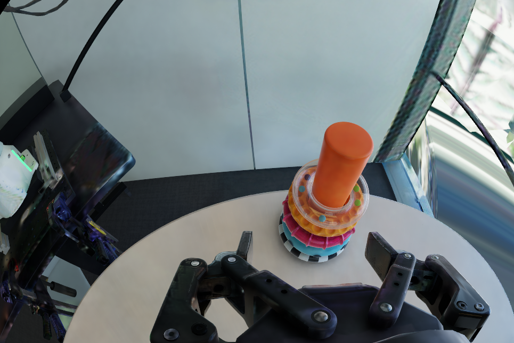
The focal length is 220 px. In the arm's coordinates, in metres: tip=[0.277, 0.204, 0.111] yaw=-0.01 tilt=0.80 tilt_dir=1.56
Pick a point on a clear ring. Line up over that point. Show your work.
Clear ring: pixel (302, 182)
Going straight down, the gripper lands at: (292, 271)
Offset right in the picture ≈ 0.000 m
Offset up in the picture ≈ 0.064 m
Picture right, in the arm's axes = (cos(yaw), sin(yaw)) = (cos(-0.01), sin(-0.01)) = (1.000, -0.010)
Picture up, in the arm's axes = (-sin(yaw), cos(yaw)) = (0.010, 1.000)
Move = offset right * picture right + offset up * picture up = 0.000 * (1.000, -0.010) + 0.064 * (0.010, 1.000) = (0.001, 0.064) m
Target = tip + move = (0.277, 0.204) + (0.001, 0.064) = (0.278, 0.268) m
Distance to move = sqrt(0.001^2 + 0.064^2) = 0.064 m
Lined up already (within 0.02 m)? 0.064 >= 0.02, so no
